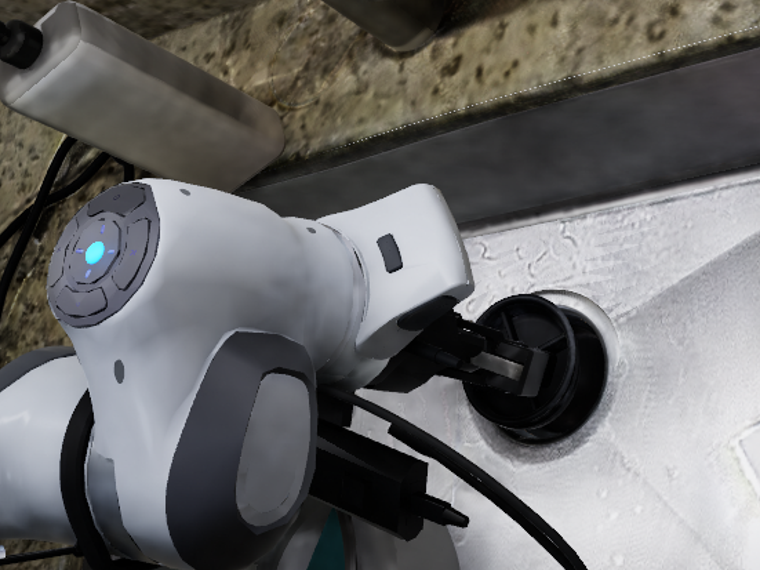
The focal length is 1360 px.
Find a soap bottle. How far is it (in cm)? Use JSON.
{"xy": [82, 77], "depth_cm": 75.7}
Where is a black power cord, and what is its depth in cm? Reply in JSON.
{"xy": [31, 221], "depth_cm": 98.3}
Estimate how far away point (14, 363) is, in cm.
69.2
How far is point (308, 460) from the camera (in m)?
0.636
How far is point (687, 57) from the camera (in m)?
0.728
